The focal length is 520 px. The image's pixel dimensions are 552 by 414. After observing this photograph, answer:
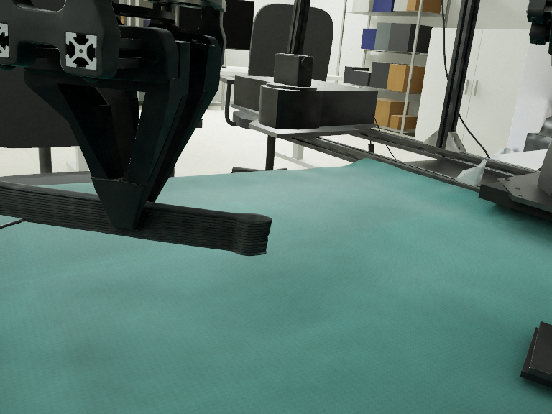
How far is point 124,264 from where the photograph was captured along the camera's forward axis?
1.224 ft

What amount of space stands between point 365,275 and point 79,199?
21.8 cm

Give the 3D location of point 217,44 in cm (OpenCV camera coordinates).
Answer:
(-2.9, -8.2, 25.9)

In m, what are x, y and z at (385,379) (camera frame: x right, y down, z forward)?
(0.056, 0.089, 0.265)

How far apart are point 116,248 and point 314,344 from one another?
0.614 feet

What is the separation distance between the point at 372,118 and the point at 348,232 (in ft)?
1.97

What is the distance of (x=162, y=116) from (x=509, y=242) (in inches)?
15.48

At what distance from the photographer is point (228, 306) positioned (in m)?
0.33

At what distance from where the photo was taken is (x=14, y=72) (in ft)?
4.66

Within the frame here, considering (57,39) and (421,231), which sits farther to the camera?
(421,231)

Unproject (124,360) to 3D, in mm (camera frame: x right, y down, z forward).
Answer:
(-77, 78, 263)

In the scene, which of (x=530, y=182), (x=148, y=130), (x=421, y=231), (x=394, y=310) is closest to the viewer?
(x=148, y=130)

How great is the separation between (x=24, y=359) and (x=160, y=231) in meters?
0.09

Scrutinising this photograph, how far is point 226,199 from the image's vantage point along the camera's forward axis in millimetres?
547

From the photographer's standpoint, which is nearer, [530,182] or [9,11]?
[9,11]

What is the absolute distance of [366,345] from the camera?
29.5cm

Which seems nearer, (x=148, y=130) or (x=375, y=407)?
(x=148, y=130)

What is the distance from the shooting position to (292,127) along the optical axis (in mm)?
872

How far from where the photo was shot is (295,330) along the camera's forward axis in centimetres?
30.5

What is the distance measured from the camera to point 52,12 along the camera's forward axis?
157 millimetres

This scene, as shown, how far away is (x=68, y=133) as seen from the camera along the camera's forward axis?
1.52 m

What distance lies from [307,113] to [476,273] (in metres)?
0.53

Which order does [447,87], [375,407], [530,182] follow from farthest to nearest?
[447,87] > [530,182] > [375,407]
